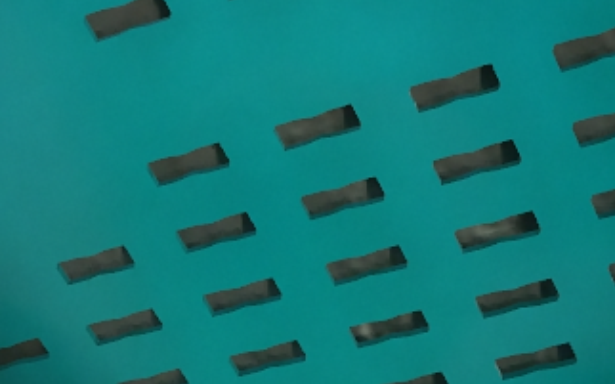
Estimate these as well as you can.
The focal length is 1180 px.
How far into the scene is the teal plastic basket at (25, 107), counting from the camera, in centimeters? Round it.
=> 13 centimeters.
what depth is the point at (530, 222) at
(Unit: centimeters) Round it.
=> Looks like 14 centimeters.
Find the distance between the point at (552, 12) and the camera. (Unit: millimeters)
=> Its depth is about 123 millimeters.
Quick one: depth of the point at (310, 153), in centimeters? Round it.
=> Approximately 13 centimeters.
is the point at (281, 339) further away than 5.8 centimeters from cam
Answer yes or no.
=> yes
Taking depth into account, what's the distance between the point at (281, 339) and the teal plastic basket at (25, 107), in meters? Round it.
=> My estimate is 0.04 meters.
